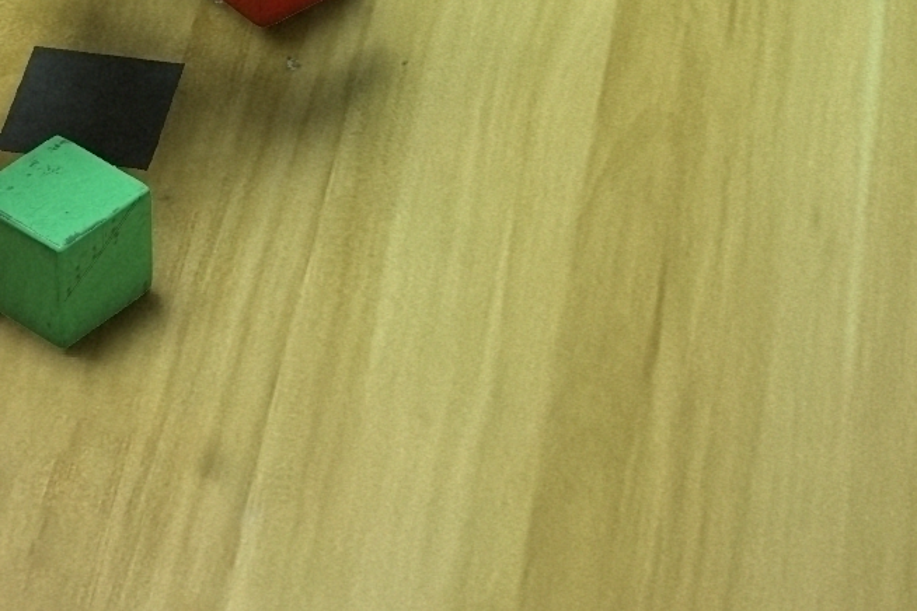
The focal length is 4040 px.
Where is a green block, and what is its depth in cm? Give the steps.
Pixel: (48, 258)
Opposite edges: (76, 144), (76, 341)
Apparent span = 341 - 144 = 197 px
True span ~ 6.0 cm
Distance = focal length * true span / apparent span = 4040 * 6.0 / 197 = 123.0 cm
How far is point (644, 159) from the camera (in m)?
1.299
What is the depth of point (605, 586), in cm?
114.5
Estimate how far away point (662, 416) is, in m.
1.202
